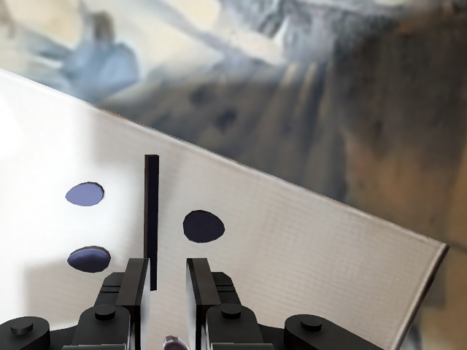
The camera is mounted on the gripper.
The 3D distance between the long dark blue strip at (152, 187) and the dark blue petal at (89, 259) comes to 4 centimeters.
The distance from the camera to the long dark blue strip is 16 centimeters.
